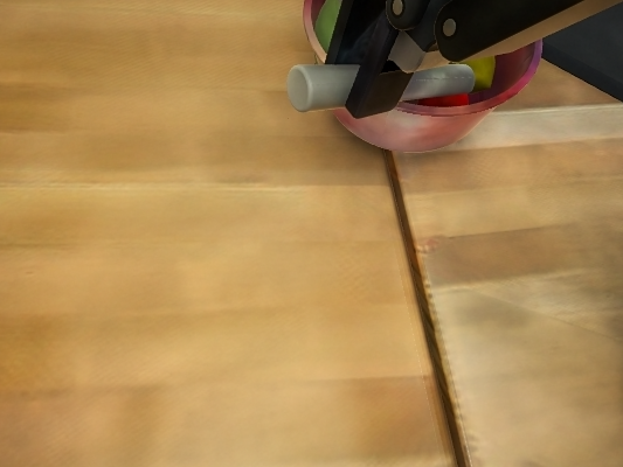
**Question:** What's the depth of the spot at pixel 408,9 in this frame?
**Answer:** 10.5 centimeters

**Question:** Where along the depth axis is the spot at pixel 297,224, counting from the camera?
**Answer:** 20.2 centimeters

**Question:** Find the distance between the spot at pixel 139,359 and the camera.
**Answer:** 17.5 centimeters

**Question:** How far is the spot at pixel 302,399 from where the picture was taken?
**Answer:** 16.9 centimeters

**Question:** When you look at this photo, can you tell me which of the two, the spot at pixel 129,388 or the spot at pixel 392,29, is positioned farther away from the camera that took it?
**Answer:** The spot at pixel 129,388

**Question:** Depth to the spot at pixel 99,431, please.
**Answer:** 16.3 centimeters

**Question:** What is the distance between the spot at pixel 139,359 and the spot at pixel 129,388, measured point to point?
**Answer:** 1.2 centimeters

